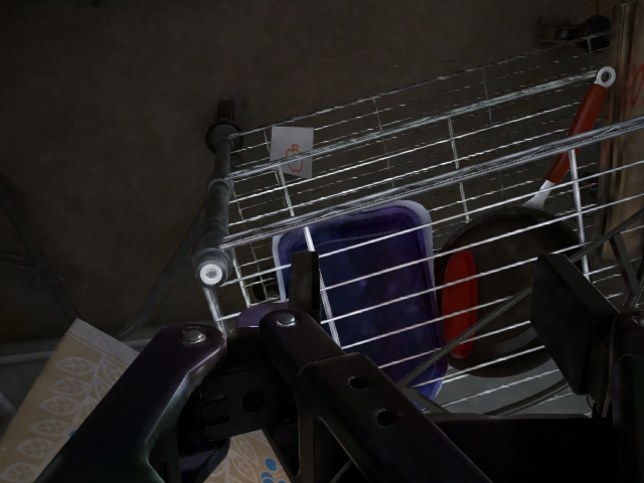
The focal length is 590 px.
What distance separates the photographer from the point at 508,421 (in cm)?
9.5

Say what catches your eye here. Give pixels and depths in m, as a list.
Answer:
- wire rack (220,140): 1.188 m
- gray clothes hanger (624,265): 0.528 m

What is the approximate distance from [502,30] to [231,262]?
1.227 metres

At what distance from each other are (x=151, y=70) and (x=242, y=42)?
0.218m

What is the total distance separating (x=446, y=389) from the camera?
118.7 centimetres

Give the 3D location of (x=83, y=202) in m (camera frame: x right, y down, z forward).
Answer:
(-0.575, -0.093, 1.417)

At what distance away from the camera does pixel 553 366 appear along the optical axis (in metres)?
1.244

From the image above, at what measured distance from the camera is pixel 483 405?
112.9cm

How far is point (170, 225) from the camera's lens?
1.466m

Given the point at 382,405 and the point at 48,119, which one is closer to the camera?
the point at 382,405

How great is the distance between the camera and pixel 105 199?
1.423m

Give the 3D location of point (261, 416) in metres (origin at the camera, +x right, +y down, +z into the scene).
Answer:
(-0.012, 0.035, 0.118)

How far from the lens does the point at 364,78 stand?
1.438 meters

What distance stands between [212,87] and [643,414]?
139.2cm

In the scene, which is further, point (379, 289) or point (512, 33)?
point (512, 33)

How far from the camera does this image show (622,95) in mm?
797

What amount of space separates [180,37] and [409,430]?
4.583 ft

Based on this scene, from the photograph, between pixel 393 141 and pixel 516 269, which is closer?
pixel 516 269
